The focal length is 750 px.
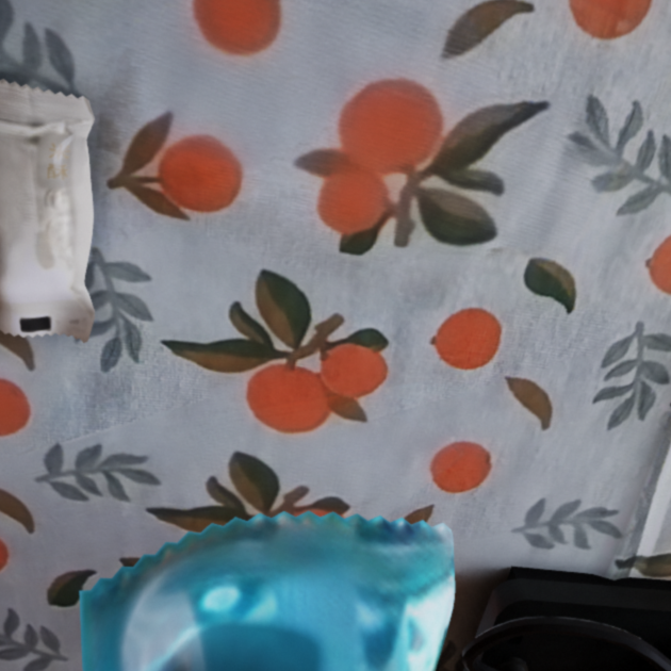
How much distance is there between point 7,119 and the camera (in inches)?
7.29

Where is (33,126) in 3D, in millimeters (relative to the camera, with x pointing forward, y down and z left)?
(186, -52, 75)

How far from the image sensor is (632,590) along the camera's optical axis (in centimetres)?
27.2

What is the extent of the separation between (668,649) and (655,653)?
0.048 meters

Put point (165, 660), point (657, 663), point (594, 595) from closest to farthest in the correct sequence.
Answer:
point (165, 660) → point (657, 663) → point (594, 595)

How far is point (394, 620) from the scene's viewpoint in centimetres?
7.8

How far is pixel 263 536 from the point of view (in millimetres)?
76

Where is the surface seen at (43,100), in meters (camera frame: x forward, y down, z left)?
(0.184, -0.058, 0.072)

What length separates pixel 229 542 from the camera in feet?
0.245

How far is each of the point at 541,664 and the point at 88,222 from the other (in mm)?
221

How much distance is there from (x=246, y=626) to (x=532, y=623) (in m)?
0.183

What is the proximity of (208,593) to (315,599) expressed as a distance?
11mm

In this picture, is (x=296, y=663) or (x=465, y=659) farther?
(x=465, y=659)

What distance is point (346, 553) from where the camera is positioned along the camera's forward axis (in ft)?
0.254

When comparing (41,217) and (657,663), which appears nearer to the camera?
(41,217)

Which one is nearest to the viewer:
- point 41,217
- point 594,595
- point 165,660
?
point 165,660

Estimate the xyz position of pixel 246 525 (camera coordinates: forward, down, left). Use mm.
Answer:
(75, 19, 9)

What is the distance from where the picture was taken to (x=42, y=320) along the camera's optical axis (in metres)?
0.210

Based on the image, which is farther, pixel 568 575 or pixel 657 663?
pixel 568 575

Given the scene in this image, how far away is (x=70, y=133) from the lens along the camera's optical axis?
0.188 metres

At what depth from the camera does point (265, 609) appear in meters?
0.077

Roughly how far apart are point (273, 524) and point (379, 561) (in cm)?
1.2
